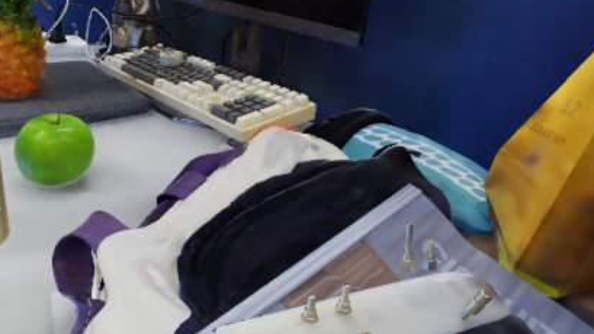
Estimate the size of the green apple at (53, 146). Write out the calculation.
True size ~ 7.7 cm
Opposite edges: (47, 114), (61, 185)
Apparent size = sqrt((61 - 47)**2 + (185 - 114)**2) = 72 px
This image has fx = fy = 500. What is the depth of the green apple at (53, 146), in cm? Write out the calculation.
Distance = focal length * true size / apparent size = 500 * 7.7 / 72 = 53.5 cm
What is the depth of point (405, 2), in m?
0.64
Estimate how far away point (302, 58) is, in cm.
80.2
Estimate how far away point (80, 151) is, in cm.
51.6
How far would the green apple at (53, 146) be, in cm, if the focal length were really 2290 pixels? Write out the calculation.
Distance = focal length * true size / apparent size = 2290 * 7.7 / 72 = 244.9 cm
